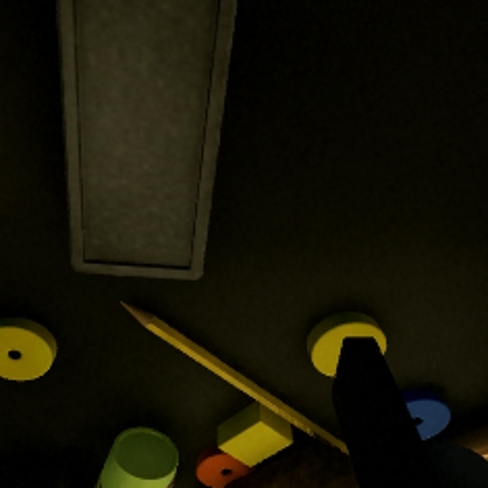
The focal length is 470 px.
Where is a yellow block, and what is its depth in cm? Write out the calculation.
Location: (258, 422)
Opposite edges: (224, 452), (282, 417)
Size in pixels = √((282 - 224)² + (452 - 417)²) = 68 px
Real size ≈ 3.7 cm
Depth = focal length × real size / size in pixels = 470 × 3.7 / 68 = 25.6 cm
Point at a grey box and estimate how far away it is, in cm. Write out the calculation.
Location: (140, 121)
Opposite edges: (62, 107), (223, 107)
Size in pixels = 223 - 62 = 161 px
Real size ≈ 4.9 cm
Depth = focal length × real size / size in pixels = 470 × 4.9 / 161 = 14.3 cm
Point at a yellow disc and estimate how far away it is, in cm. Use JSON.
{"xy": [9, 358], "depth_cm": 22.9}
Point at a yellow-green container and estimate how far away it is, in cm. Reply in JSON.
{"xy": [127, 484], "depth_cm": 24.3}
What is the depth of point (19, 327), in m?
0.219
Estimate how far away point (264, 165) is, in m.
0.185
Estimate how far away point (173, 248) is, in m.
0.174
